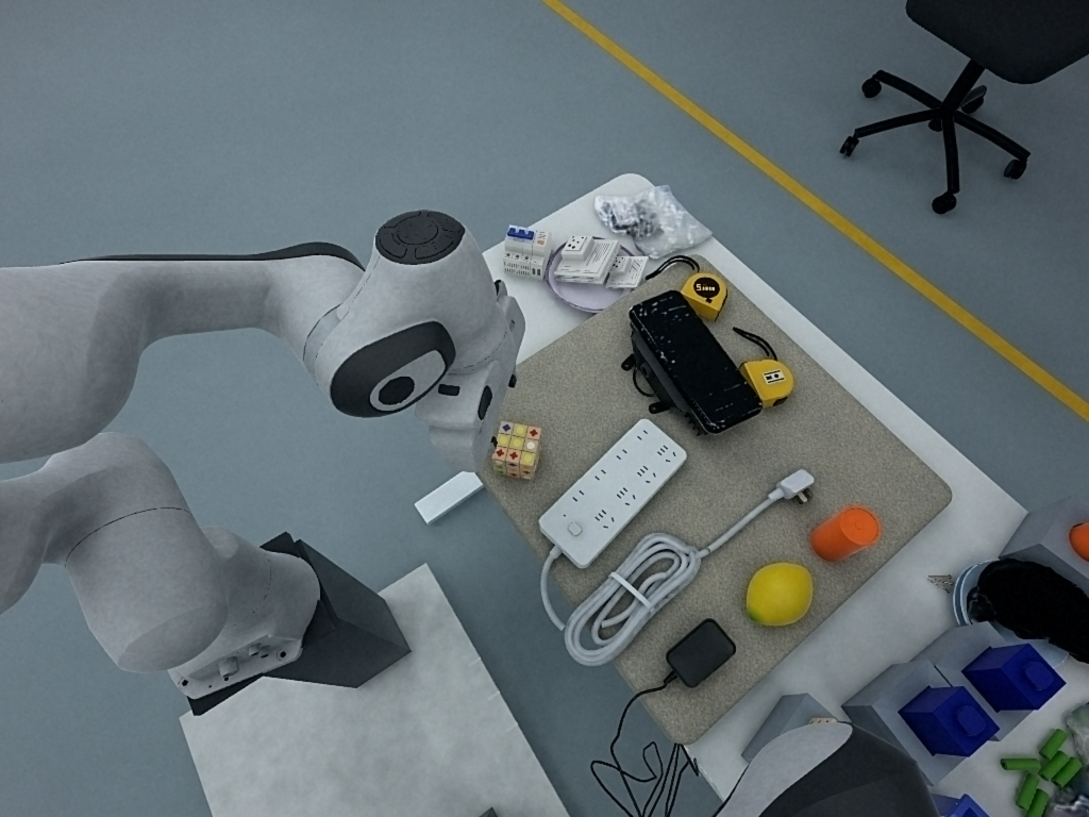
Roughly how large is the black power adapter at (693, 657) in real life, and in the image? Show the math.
Physical size ≈ 9.1 cm
Edge pixels: (666, 681), (725, 632)
Apparent size = √((725 − 666)² + (681 − 632)²) = 77 px
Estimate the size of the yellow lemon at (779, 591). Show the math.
Physical size ≈ 7.2 cm
Edge pixels: (779, 563), (779, 625)
Apparent size = 625 − 563 = 62 px
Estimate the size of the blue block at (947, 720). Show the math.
Physical size ≈ 8.6 cm
Edge pixels: (922, 690), (974, 752)
Apparent size = √((974 − 922)² + (752 − 690)²) = 81 px
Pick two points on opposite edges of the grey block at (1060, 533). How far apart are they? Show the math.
Physical size ≈ 10.0 cm
Edge pixels: (1047, 566), (1076, 498)
Apparent size = √((1076 − 1047)² + (566 − 498)²) = 74 px
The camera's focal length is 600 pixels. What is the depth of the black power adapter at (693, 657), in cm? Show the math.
Depth = focal length × physical size ÷ apparent size = 600 × 9.1 ÷ 77 = 70.9 cm
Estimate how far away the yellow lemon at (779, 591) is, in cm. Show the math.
Depth = focal length × physical size ÷ apparent size = 600 × 7.2 ÷ 62 = 69.7 cm
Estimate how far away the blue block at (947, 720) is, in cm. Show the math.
Depth = focal length × physical size ÷ apparent size = 600 × 8.6 ÷ 81 = 63.7 cm
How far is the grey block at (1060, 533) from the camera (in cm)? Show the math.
Depth = focal length × physical size ÷ apparent size = 600 × 10.0 ÷ 74 = 81.1 cm
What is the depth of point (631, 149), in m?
2.230
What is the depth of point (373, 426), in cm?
171.9
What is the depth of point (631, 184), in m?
1.156
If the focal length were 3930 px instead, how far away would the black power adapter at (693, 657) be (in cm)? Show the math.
Depth = focal length × physical size ÷ apparent size = 3930 × 9.1 ÷ 77 = 464.5 cm
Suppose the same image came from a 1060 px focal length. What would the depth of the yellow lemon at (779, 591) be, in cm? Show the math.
Depth = focal length × physical size ÷ apparent size = 1060 × 7.2 ÷ 62 = 123.1 cm
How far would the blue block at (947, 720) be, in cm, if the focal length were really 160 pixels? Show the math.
Depth = focal length × physical size ÷ apparent size = 160 × 8.6 ÷ 81 = 17.0 cm
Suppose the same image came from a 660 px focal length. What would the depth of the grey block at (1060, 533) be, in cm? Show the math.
Depth = focal length × physical size ÷ apparent size = 660 × 10.0 ÷ 74 = 89.2 cm
